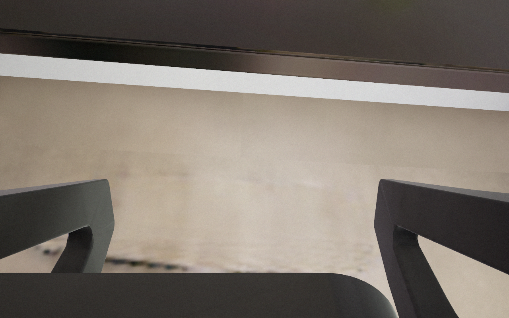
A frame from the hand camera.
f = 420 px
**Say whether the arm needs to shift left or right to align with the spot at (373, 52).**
Should be right.

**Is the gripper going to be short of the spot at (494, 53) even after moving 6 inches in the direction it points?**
yes

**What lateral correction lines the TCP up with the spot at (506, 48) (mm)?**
213 millimetres right or so.

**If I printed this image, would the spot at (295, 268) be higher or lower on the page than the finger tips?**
The spot at (295, 268) is lower in the image.

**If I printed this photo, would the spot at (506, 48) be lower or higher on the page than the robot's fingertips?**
In the photo, the spot at (506, 48) appears higher than the robot's fingertips.

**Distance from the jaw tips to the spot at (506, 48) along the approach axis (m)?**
Around 0.264 metres forward.

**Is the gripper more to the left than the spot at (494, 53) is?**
yes

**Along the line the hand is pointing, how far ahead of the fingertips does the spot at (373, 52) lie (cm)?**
Around 24.9 centimetres to go.

